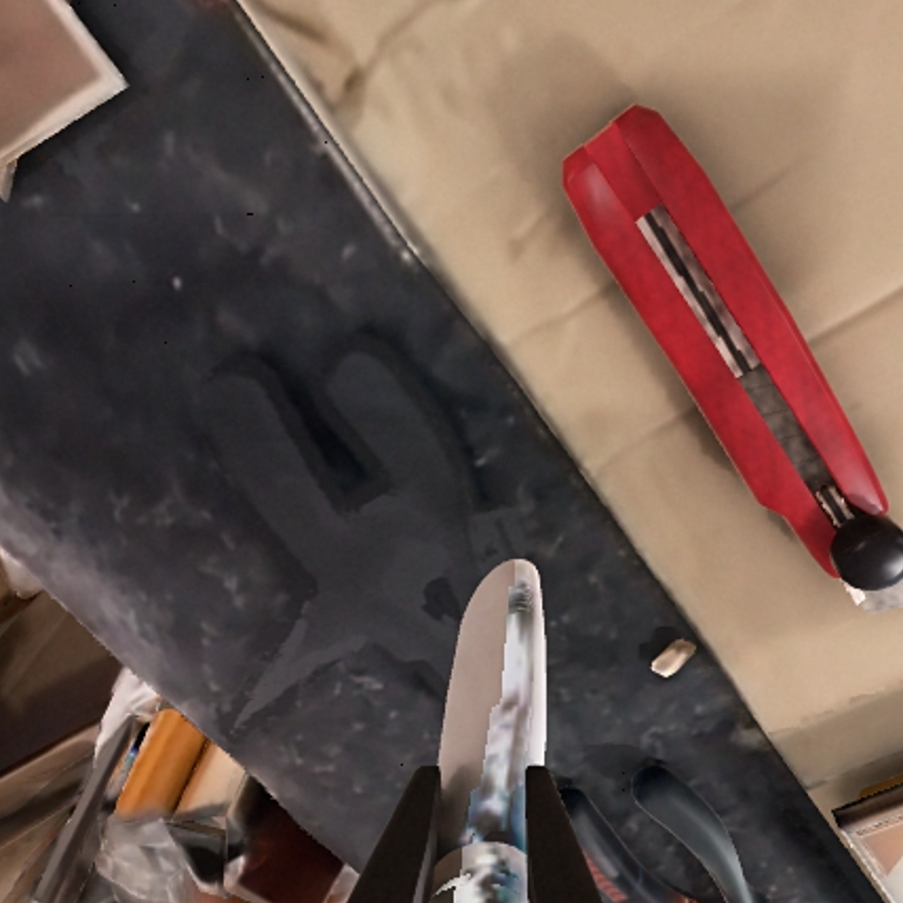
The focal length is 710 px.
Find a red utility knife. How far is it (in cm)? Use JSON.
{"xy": [733, 382], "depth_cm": 17.6}
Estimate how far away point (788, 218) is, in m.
0.172
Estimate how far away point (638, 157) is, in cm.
15.3
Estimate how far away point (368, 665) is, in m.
0.245
